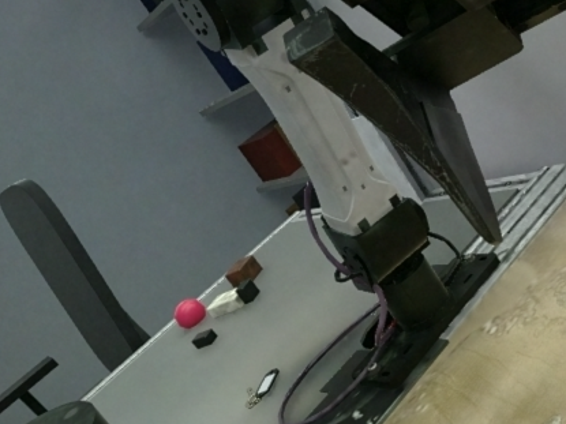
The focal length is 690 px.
**Which is at a greater distance from the camera, the spot at pixel (x=128, y=367) or the spot at pixel (x=423, y=74)? Use a full sentence.**
From the camera's viewpoint, the farther of the spot at pixel (x=128, y=367) and the spot at pixel (x=423, y=74) is the spot at pixel (x=128, y=367).

**Find the distance between the spot at pixel (x=360, y=420) and the camera. Use a full sentence.**
The camera is separated from the spot at pixel (x=360, y=420) by 25.4in.

**Please report the distance between the lens and the spot at pixel (x=288, y=228). Use a full sentence.**
The spot at pixel (x=288, y=228) lies at roughly 55.3in from the camera.

